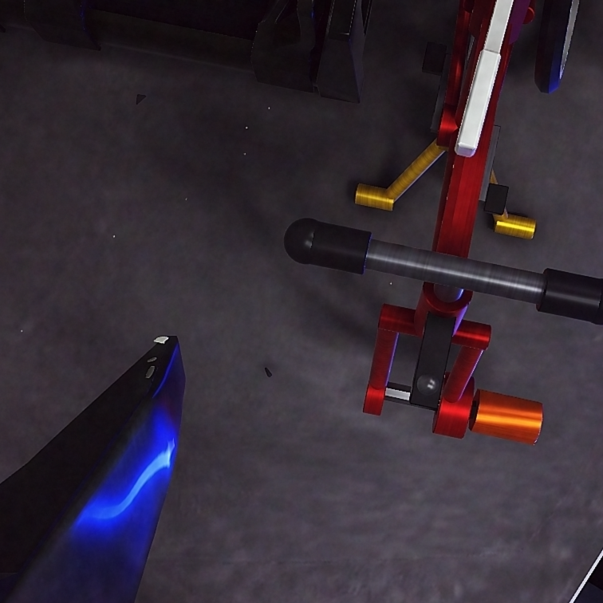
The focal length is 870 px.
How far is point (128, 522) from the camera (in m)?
0.129
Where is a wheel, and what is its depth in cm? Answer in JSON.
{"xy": [550, 75], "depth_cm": 28.0}
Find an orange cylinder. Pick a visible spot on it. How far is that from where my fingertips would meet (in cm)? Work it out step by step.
Where the fingertips would meet: pixel (395, 361), depth ≈ 15.4 cm
Orange cylinder: pixel (521, 427), depth ≈ 28.3 cm
Forward = object depth − fingertip depth = 28.3 − 15.4 = 12.9 cm
Right of the fingertips ≈ 4.1 cm
Down from the fingertips ≈ 3.0 cm
Straight-line distance = √(forward² + right² + down²) = √(12.9² + 4.1² + 3.0²) = 13.9 cm
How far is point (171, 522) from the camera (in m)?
0.342
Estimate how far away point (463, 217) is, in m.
0.220
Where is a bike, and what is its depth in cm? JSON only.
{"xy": [348, 250], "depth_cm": 19.1}
